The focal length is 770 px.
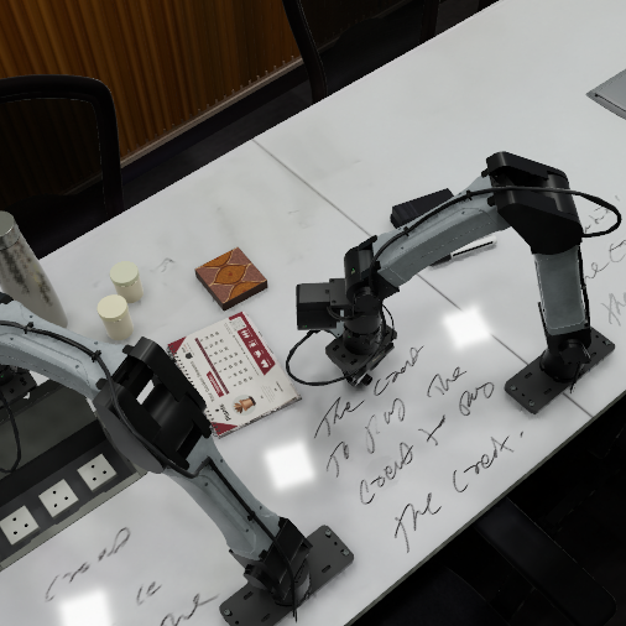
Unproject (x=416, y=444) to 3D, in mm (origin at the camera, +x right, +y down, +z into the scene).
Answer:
(164, 210, 1219)

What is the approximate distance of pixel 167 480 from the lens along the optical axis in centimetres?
118.3

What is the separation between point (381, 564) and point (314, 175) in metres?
0.829

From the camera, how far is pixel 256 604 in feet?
3.417

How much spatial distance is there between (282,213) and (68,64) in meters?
1.117

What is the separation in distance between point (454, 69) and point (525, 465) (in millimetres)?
996

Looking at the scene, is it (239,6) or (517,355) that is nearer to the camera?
(517,355)

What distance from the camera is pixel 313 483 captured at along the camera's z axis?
1.179m

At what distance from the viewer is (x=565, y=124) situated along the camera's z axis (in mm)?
1686

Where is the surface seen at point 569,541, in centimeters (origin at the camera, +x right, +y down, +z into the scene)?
(62.7, 55.9, 187.9)

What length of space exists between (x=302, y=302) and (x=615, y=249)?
68.6 cm

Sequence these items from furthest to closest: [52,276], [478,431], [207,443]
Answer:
[52,276], [478,431], [207,443]

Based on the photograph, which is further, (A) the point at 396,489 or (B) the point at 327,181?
(B) the point at 327,181

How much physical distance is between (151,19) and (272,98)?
664 millimetres

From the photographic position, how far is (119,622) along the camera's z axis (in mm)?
1046

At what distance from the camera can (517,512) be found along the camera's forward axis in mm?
1210

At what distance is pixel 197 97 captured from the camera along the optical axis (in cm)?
269.5

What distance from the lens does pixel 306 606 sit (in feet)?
3.479

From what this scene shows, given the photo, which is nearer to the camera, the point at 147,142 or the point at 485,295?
the point at 485,295

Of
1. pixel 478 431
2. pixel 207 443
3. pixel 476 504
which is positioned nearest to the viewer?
pixel 207 443

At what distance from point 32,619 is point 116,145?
959mm

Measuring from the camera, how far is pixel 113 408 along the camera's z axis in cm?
75.2

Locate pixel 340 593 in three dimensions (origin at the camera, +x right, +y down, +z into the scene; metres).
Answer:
(0.040, 0.400, 1.072)
